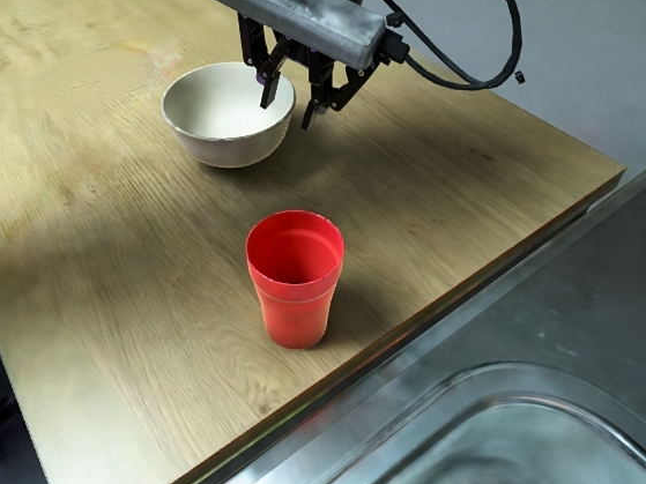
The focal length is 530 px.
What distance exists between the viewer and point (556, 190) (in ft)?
1.978

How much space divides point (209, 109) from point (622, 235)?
47.4 cm

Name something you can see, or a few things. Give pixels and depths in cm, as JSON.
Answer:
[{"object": "red cup", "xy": [299, 240], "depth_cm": 44.3}]

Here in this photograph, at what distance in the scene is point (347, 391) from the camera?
447 millimetres

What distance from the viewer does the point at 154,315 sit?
1.565 ft

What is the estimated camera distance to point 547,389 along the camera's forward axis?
17.87 inches

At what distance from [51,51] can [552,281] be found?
754mm

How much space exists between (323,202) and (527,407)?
271mm

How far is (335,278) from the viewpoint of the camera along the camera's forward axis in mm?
396

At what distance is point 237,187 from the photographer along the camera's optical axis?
59.0 cm

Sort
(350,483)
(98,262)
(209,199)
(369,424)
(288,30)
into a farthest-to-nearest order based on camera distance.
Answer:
(209,199)
(98,262)
(369,424)
(350,483)
(288,30)

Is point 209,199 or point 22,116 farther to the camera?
point 22,116

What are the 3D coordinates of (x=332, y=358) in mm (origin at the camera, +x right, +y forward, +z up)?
(6, 458, -98)

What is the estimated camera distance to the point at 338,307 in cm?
49.2

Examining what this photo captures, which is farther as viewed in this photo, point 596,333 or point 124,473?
point 596,333

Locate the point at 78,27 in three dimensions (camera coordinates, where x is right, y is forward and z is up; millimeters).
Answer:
(-401, 823, 351)

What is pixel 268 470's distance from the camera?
1.322 ft

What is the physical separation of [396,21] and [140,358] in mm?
338
